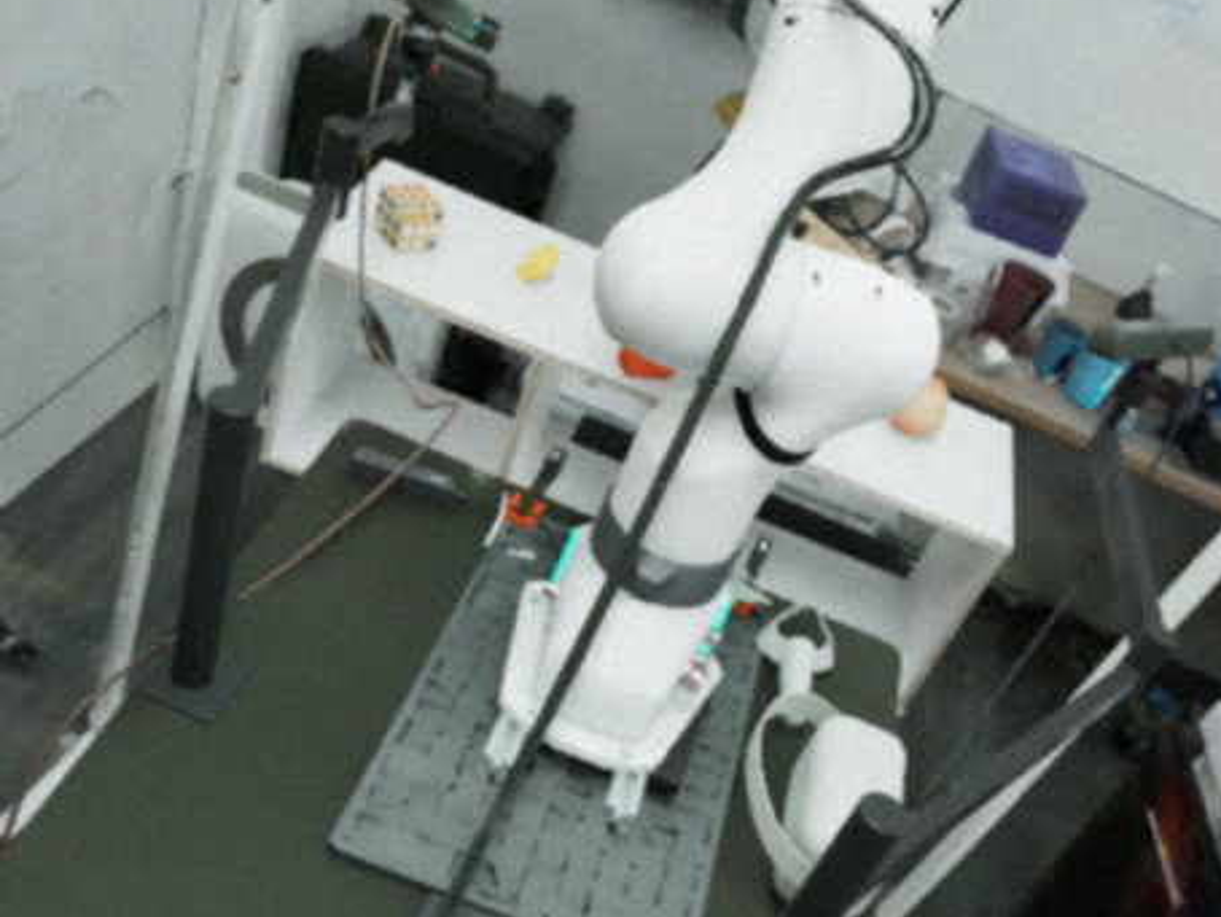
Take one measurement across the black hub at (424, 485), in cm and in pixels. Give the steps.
Real size ≈ 5.4 cm
Opposite edges: (398, 476), (454, 495)
Apparent size = √((454 − 398)² + (495 − 476)²) = 59 px
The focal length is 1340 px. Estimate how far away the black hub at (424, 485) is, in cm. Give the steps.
Depth = focal length × real size / apparent size = 1340 × 5.4 / 59 = 122.6 cm
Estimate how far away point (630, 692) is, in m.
1.039
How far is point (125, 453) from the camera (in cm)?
243.1
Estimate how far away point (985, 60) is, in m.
2.394
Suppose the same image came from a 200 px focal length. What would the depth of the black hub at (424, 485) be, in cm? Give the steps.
Depth = focal length × real size / apparent size = 200 × 5.4 / 59 = 18.3 cm
